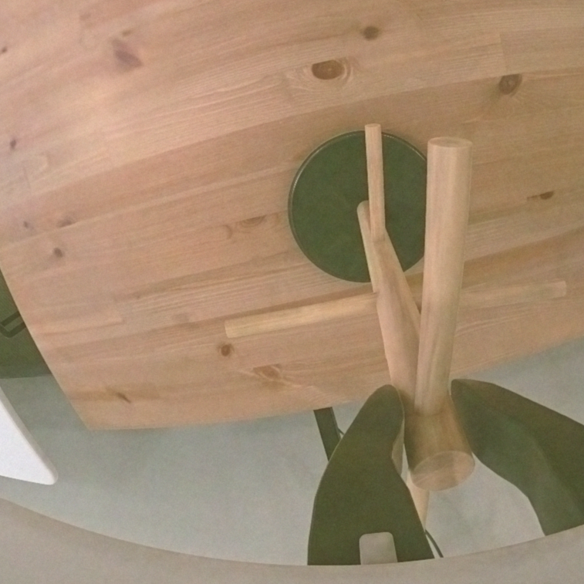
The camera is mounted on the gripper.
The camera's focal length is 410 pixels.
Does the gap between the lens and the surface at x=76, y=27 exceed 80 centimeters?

No.

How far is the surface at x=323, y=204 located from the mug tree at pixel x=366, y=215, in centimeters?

Close to 6.4 centimeters.

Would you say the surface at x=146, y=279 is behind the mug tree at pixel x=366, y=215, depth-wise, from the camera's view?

Yes.

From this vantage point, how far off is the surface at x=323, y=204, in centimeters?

It's about 38.2 centimeters away.

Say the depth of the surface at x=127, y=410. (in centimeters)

I'd say 57.4 centimeters.

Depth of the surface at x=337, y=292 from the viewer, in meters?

The depth is 0.457 meters.

